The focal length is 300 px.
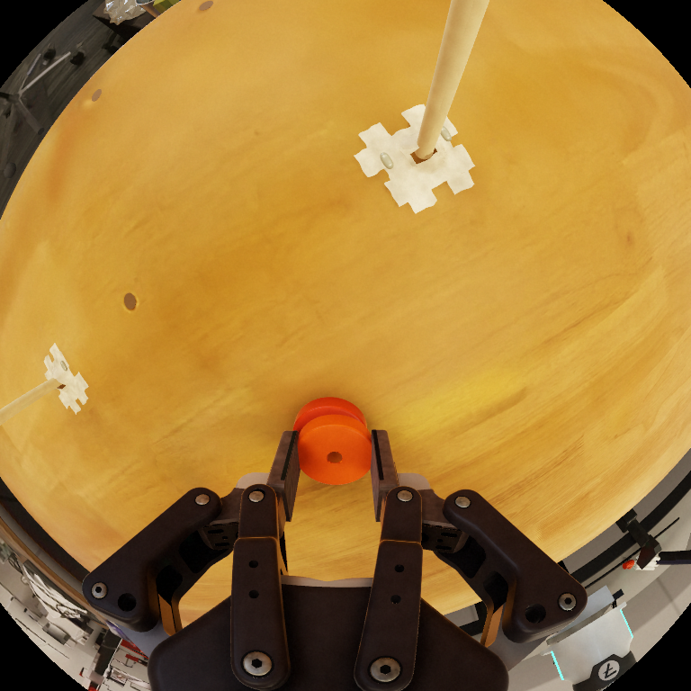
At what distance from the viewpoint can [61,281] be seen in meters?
0.119

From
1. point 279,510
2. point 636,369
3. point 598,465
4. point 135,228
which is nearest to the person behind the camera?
point 279,510

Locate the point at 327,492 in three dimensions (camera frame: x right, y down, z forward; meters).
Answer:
(-0.011, 0.088, 0.162)

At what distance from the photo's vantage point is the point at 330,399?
13.7 cm

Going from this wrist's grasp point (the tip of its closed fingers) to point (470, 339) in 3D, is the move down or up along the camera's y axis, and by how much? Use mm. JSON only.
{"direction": "up", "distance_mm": 50}

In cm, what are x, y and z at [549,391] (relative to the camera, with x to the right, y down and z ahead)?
(11.7, 2.7, 14.1)

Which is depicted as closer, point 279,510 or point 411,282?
point 279,510

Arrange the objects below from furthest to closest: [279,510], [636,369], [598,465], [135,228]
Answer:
[598,465]
[636,369]
[135,228]
[279,510]

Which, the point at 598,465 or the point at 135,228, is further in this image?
the point at 598,465

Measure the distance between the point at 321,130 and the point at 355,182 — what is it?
2.8 centimetres

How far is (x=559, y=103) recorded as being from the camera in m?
0.089

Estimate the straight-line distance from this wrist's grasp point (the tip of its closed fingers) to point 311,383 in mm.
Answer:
32

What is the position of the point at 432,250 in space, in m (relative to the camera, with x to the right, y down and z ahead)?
(0.037, -0.040, 0.118)

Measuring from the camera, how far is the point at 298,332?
13.0cm

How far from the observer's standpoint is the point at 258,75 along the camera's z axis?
0.090 m

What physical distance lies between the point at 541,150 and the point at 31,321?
0.329m

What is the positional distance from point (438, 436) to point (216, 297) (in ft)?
0.432

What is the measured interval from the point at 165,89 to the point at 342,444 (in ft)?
0.642

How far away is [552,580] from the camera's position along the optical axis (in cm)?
4.6

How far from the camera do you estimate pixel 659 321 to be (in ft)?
0.414

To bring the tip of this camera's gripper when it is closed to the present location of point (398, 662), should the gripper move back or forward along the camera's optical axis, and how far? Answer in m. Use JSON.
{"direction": "back", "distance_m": 0.100}

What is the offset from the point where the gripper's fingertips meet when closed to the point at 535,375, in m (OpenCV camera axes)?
(0.108, -0.031, 0.004)

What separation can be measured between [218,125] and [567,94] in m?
0.181

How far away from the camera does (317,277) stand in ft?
0.401

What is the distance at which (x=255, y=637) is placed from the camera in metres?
0.038

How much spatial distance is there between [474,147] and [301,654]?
180 mm
